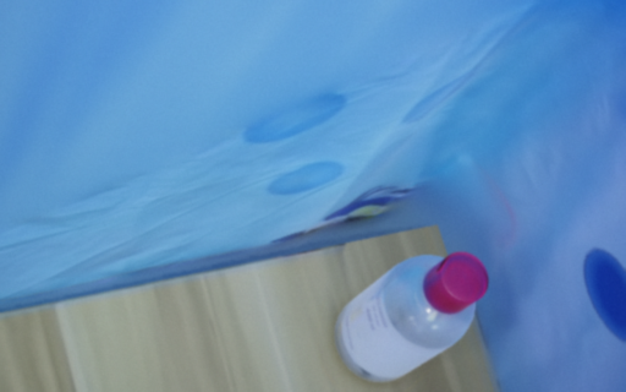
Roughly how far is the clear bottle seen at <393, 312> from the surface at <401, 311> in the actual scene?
About 0.009 metres.
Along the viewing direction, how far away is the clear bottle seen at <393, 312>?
About 1.137 metres.
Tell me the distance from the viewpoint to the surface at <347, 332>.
About 1.211 metres.
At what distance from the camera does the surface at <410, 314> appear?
About 1.126 metres.
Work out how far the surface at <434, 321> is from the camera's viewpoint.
About 1.124 metres.
